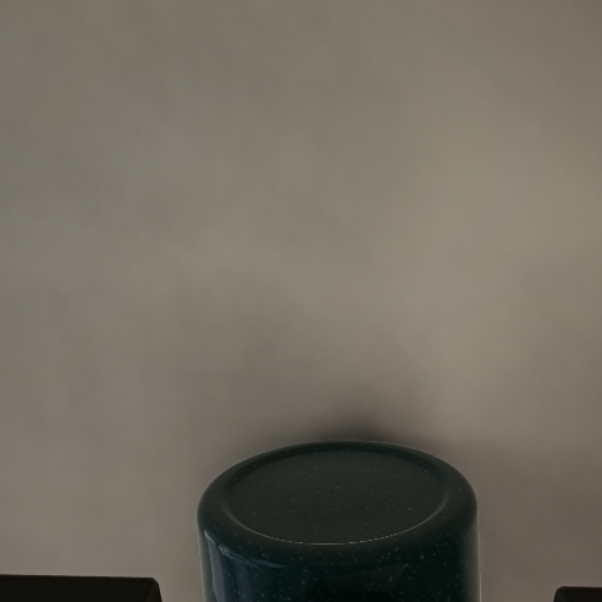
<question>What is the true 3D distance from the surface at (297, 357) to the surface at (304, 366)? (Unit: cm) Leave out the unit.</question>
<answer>0.5</answer>
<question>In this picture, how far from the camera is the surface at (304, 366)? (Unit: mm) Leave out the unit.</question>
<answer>241</answer>
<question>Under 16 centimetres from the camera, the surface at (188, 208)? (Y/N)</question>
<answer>N.</answer>
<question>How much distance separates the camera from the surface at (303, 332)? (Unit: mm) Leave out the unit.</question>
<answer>239</answer>
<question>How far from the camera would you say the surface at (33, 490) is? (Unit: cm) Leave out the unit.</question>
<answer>25.6</answer>
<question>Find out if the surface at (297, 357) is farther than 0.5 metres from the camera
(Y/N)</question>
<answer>N.</answer>
